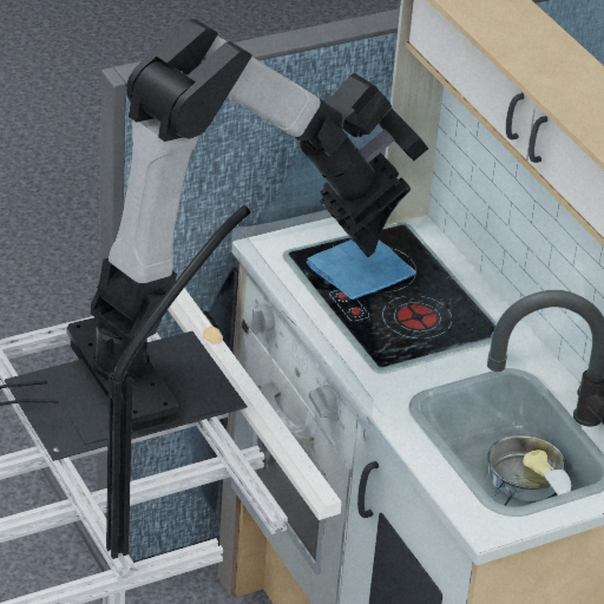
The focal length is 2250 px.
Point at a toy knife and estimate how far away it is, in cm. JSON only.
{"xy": [530, 460], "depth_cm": 279.8}
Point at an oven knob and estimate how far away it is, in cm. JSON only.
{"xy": [327, 401], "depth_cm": 287.0}
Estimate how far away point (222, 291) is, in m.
3.206
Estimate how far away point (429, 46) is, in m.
2.870
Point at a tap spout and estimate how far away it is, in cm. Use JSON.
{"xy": [544, 300], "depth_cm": 268.0}
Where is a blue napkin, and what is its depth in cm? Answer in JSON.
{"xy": [383, 266], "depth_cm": 300.5}
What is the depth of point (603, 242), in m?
2.601
